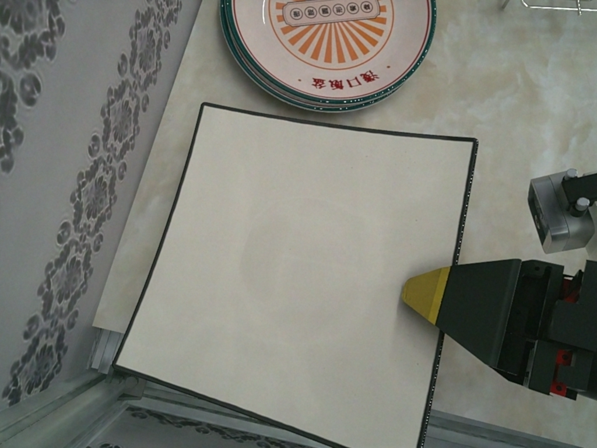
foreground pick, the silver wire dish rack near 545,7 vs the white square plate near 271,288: the white square plate
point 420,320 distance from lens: 25.9 cm
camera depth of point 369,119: 39.8 cm
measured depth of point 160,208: 36.2 cm
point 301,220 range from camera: 30.4 cm
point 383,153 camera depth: 29.4 cm
